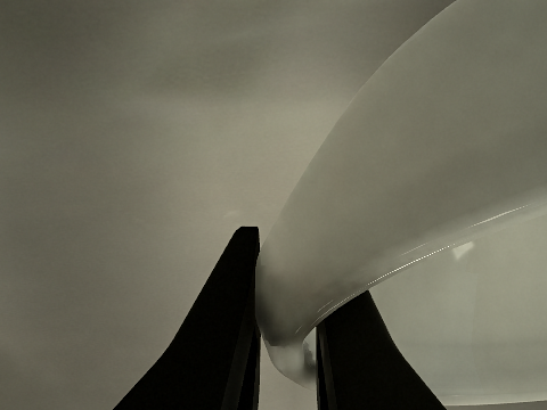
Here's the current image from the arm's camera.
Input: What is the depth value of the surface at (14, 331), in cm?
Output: 43.4 cm
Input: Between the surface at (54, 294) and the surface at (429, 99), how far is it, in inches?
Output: 13.6 in
